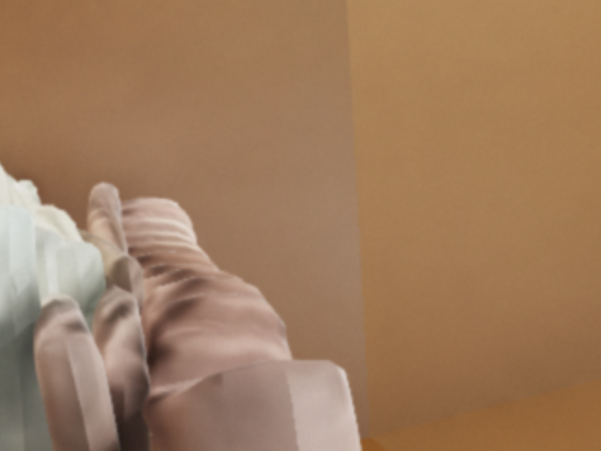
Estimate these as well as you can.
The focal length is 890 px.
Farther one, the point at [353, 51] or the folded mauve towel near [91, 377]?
Looks like the point at [353, 51].
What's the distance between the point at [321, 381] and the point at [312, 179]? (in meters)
Somewhere around 0.443 meters.
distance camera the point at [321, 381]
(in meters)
Roughly 0.280 meters.
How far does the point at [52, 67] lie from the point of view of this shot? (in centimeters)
It's 59.9 centimeters away.
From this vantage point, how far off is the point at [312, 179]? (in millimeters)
The camera is 715 millimeters from the point at [312, 179].
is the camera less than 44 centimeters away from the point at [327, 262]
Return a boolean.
False
